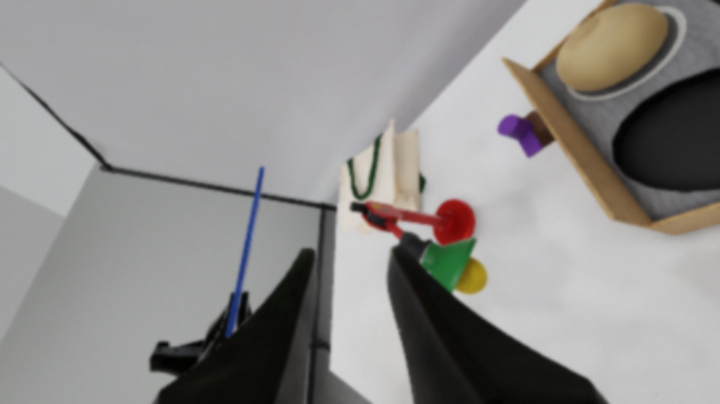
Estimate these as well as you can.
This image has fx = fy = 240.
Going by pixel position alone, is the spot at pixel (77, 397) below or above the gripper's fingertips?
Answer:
below
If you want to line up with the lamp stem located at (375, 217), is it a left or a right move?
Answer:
right
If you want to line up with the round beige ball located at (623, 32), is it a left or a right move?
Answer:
right
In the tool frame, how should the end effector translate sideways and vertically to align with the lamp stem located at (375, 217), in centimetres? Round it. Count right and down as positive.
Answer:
(5, 9)
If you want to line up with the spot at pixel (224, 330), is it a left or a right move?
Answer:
left
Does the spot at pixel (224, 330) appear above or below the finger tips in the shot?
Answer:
below
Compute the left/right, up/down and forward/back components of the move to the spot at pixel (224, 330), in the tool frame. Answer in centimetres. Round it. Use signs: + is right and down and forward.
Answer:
(-12, 14, 7)
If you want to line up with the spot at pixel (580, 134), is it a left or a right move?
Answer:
right
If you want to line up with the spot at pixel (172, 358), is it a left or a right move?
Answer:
left
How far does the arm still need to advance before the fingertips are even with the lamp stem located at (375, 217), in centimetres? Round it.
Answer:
21
